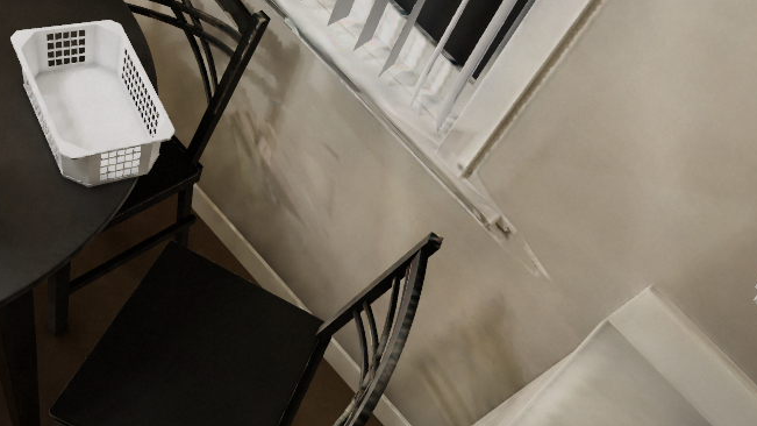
Edge to edge, the white plastic basket spans 0.7 feet.
The real-world length of the white plastic basket comes to approximately 1.0 feet.
distance from the black chair at (180, 175) to the white plastic basket at (88, 114) is roughly 1.3 feet
